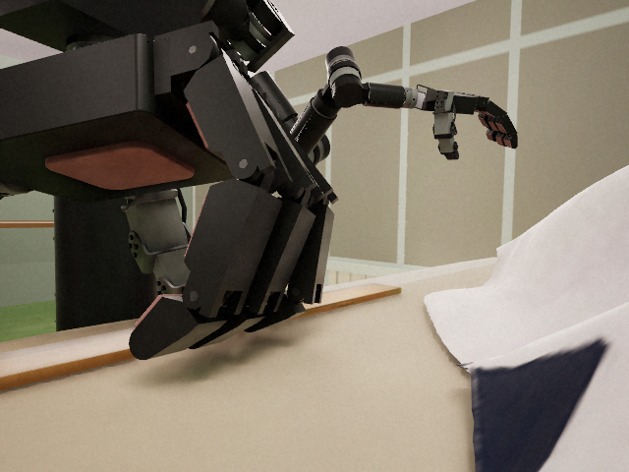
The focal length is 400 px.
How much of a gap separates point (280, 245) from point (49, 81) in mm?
132

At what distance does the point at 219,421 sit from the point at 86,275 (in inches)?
23.88

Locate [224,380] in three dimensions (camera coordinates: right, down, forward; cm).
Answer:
(-4.0, 6.4, 17.7)

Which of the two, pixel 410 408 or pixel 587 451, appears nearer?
pixel 587 451

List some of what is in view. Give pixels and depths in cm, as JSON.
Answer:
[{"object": "long wooden ruler", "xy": [17, 362], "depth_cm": 17.6}]

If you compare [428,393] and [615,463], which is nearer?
[615,463]

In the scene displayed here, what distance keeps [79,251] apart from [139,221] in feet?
1.403

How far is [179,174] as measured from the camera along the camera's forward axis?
24.5cm

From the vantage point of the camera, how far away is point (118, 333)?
22.0cm

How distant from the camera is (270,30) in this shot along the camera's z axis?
3.486 ft

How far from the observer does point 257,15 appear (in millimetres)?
1032

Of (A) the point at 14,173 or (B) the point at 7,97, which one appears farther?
(A) the point at 14,173

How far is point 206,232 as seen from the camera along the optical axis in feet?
0.535

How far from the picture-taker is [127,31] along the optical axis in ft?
2.124

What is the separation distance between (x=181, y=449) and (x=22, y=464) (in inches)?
1.75

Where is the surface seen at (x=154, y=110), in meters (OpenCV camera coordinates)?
(-0.071, -0.056, 0.177)

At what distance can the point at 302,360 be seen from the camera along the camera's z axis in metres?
0.202

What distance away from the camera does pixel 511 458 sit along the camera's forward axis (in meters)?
0.103
